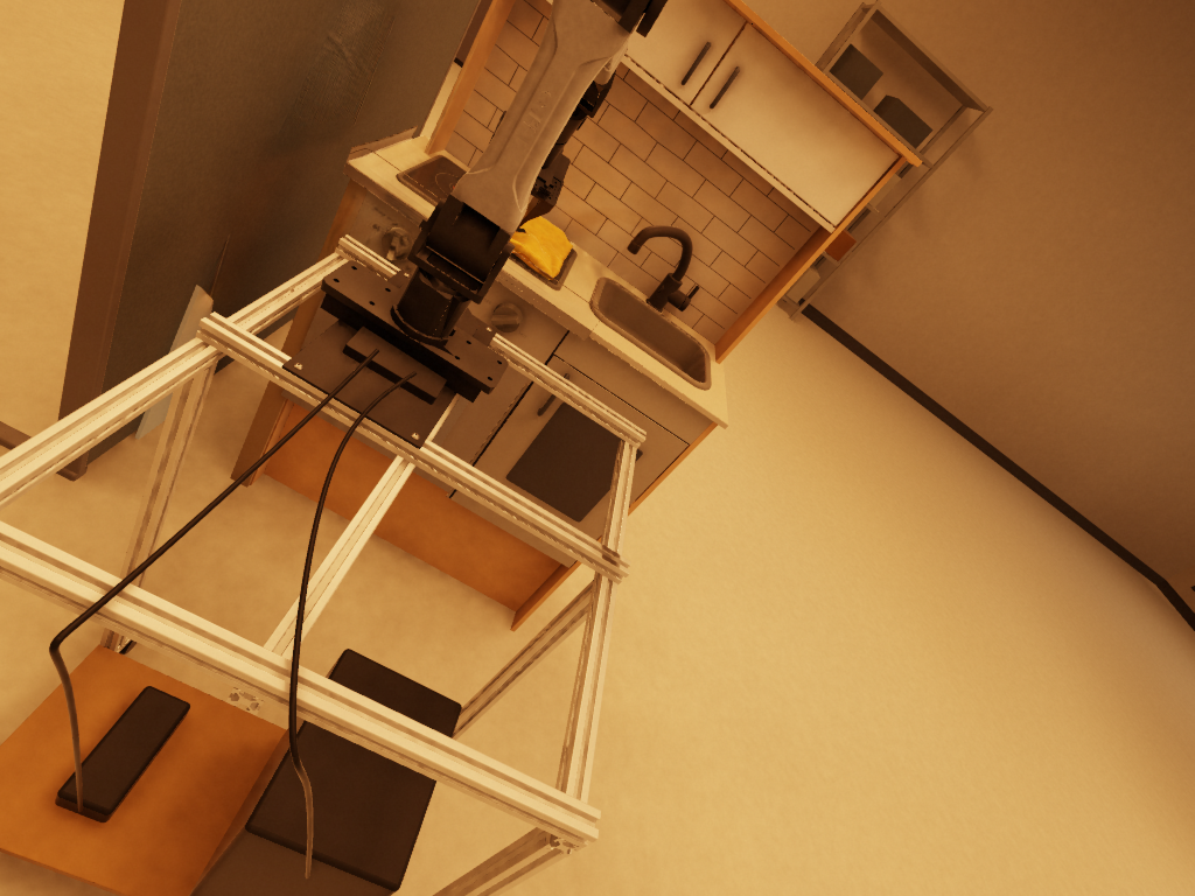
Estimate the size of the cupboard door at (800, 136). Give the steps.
Real span ~ 29.3 cm
Endpoints: (718, 64), (865, 193)
Apparent span = sqrt((865 - 718)**2 + (193 - 64)**2) = 196 px
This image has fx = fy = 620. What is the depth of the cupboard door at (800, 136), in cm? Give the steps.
Depth = focal length * real span / apparent span = 620 * 29.3 / 196 = 92.7 cm
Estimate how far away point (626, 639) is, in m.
1.513
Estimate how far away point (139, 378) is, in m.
0.491
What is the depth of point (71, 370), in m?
0.903
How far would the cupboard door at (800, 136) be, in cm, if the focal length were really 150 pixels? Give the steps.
Depth = focal length * real span / apparent span = 150 * 29.3 / 196 = 22.4 cm
